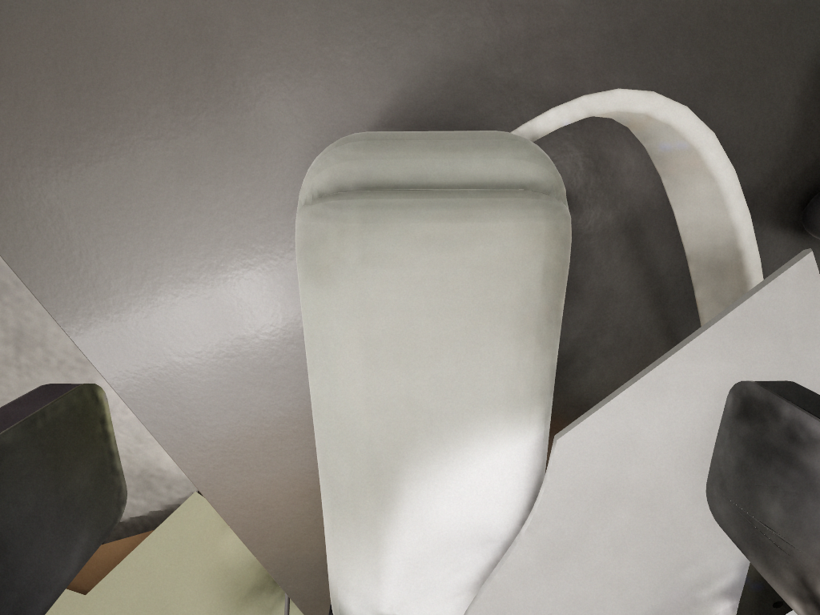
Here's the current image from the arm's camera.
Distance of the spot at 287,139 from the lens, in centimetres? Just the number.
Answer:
15.1
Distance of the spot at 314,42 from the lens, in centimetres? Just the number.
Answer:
14.0
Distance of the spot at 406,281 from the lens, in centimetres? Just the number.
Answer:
9.0
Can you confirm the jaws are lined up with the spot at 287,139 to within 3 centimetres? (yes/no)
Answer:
no
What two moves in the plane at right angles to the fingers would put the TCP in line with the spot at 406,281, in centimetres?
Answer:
left: 0.2, then up: 1.6
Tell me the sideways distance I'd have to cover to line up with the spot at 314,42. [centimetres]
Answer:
left: 3.3
